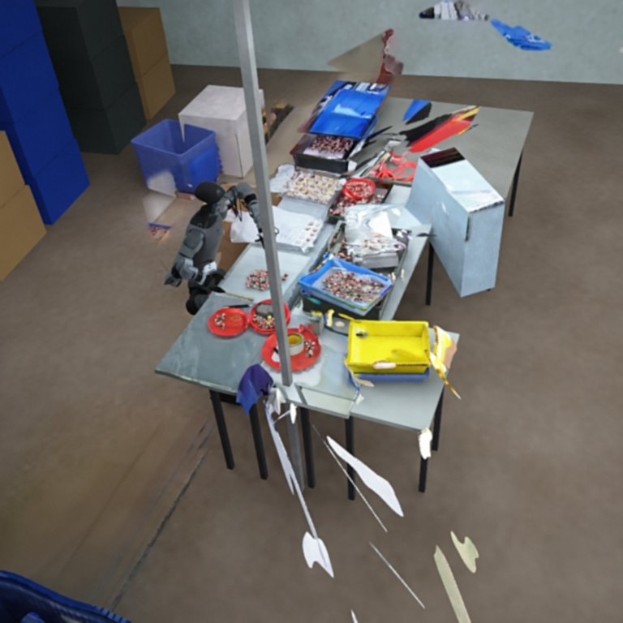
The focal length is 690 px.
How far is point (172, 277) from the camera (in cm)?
309.1
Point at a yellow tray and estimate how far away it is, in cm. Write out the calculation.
Location: (395, 341)
Endpoints: (348, 345), (429, 347)
Span in the image = sqrt((429 - 348)^2 + (347 - 345)^2) = 81 px
Real span: about 33.2 cm
Depth = focal length * real span / span in the image = 690 * 33.2 / 81 = 282.8 cm
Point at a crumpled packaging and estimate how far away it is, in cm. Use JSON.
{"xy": [353, 230], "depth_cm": 330.0}
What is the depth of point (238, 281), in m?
3.401
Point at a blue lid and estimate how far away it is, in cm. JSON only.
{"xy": [345, 103], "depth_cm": 454.5}
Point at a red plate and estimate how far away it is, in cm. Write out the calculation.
Location: (237, 320)
Endpoints: (207, 323), (249, 320)
Span in the image = sqrt((249 - 207)^2 + (323 - 320)^2) = 42 px
Real span: about 18.9 cm
Depth = focal length * real span / span in the image = 690 * 18.9 / 42 = 310.5 cm
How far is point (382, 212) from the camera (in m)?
3.416
